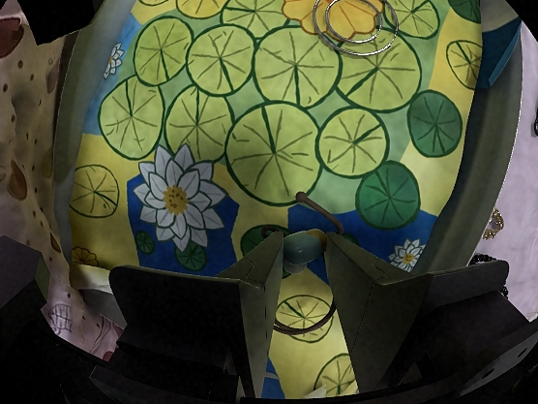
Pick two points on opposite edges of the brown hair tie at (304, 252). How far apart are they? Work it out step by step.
True span ≈ 1.7 cm
Edges: (304, 230), (304, 268)
Span in pixels = 268 - 230 = 38 px
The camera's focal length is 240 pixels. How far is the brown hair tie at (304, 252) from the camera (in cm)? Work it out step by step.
Distance = focal length · true span / span in pixels = 240 · 1.7 / 38 = 10.7 cm
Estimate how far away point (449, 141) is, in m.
0.116
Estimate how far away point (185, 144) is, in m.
0.128
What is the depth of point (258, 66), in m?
0.117
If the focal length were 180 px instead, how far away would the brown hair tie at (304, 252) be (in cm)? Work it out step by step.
Distance = focal length · true span / span in pixels = 180 · 1.7 / 38 = 8.1 cm
